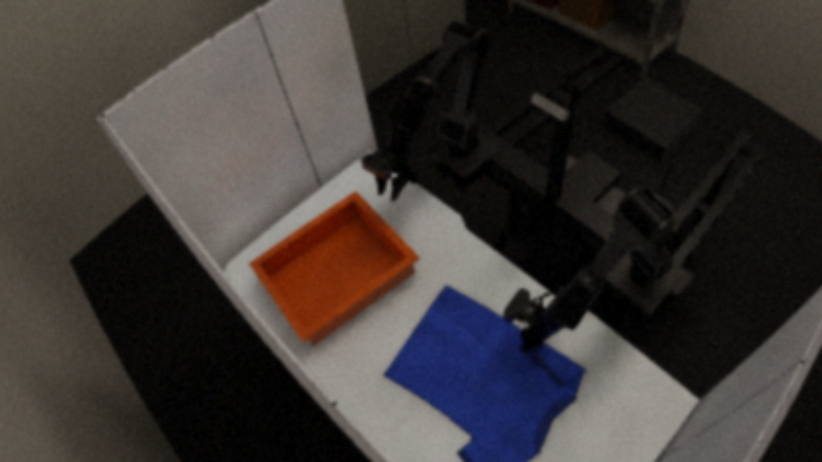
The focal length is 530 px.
1. Is the tub seen at <308, 291> more than 0.7 metres in width? Reply YES or NO.
NO
2. Depth estimate for the tub seen at <308, 291>, please.
1.38 metres
